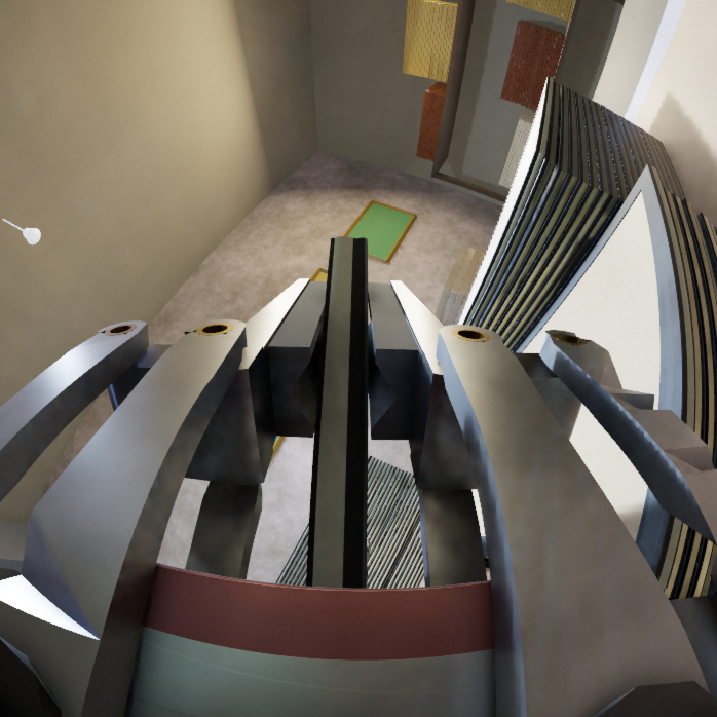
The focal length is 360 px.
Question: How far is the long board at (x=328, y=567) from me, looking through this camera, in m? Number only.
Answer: 0.059

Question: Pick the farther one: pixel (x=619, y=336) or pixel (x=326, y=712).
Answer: pixel (x=619, y=336)

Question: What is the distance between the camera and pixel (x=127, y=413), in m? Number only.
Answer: 0.029

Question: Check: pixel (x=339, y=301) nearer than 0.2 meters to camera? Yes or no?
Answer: Yes

